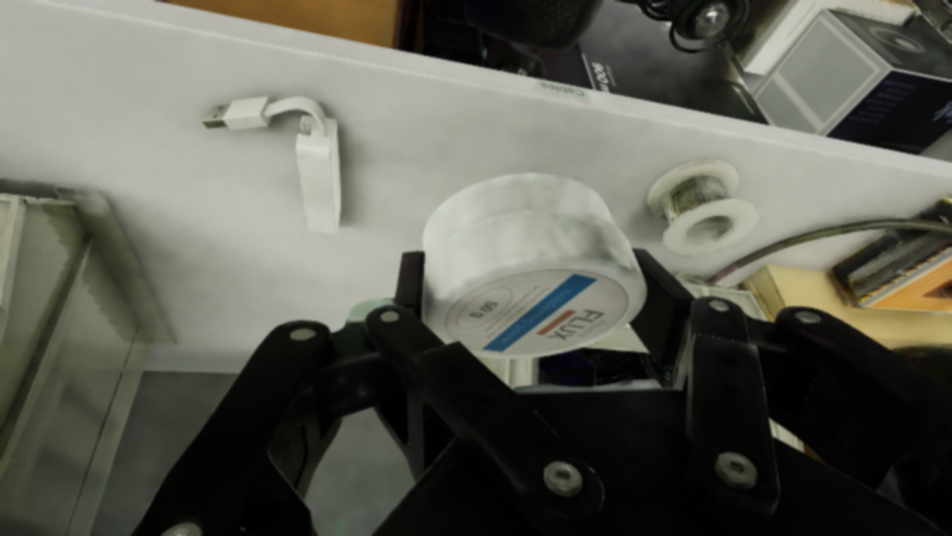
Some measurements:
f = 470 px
the solder wire spool seen at 691,218 vs the white usb adapter seen at 316,143 closer to fingers = the white usb adapter
